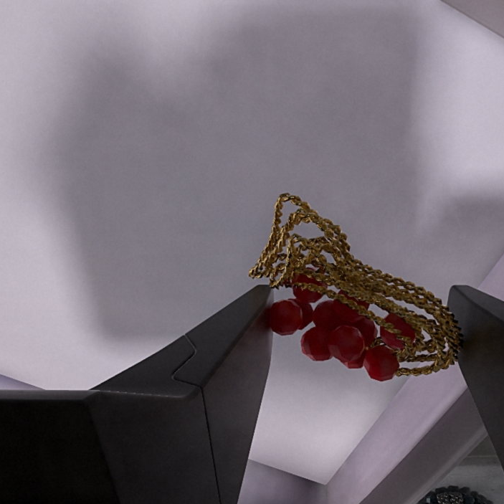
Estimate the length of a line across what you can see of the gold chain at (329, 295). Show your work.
Real size: about 5.1 cm
Opposite edges: (263, 248), (436, 372)
Apparent size = sqrt((436 - 263)^2 + (372 - 248)^2) = 213 px
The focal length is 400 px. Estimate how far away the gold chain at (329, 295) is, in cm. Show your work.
Depth = focal length * real size / apparent size = 400 * 5.1 / 213 = 9.6 cm
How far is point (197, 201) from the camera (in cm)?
13.5
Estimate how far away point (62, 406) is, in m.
0.033
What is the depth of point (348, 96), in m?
0.119
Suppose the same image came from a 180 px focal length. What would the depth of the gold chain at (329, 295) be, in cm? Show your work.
Depth = focal length * real size / apparent size = 180 * 5.1 / 213 = 4.3 cm
